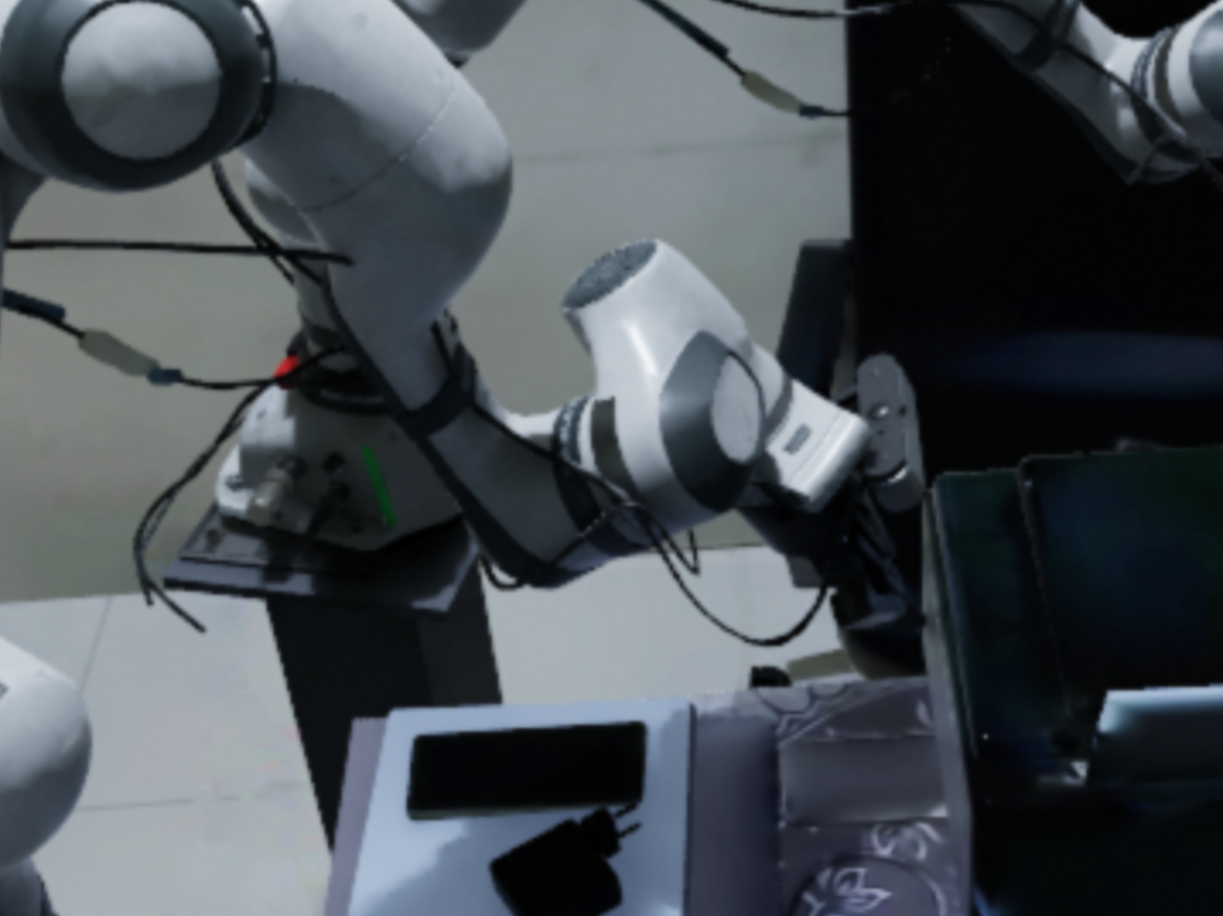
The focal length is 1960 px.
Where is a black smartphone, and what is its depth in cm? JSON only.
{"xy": [544, 767], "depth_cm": 133.2}
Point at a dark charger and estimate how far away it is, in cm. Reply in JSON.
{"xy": [572, 897], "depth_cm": 121.3}
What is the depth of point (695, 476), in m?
1.099
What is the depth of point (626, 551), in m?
1.146
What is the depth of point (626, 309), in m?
1.140
